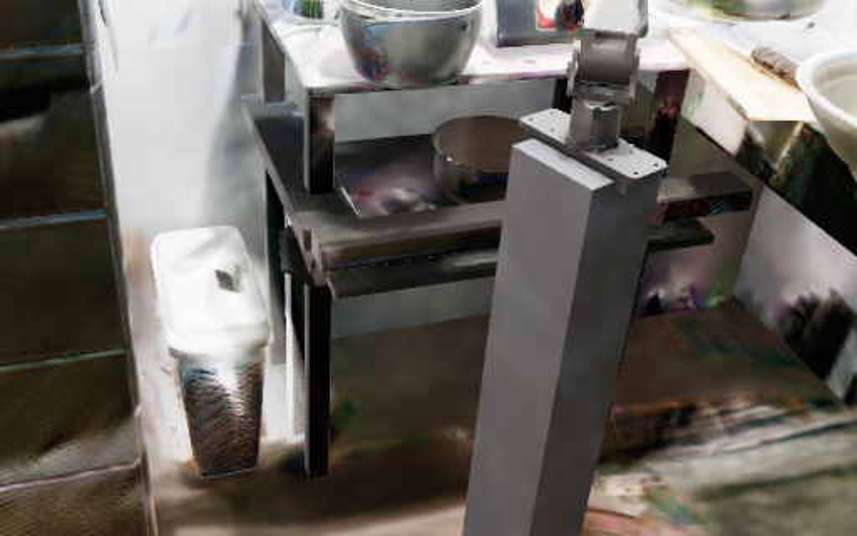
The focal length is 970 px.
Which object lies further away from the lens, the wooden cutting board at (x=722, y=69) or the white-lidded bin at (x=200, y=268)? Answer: The white-lidded bin
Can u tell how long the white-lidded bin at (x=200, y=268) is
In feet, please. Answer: 1.5 feet
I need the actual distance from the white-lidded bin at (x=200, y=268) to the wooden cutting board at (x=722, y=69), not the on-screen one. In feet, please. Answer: 3.2 feet
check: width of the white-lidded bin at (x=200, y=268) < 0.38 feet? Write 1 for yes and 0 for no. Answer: 0
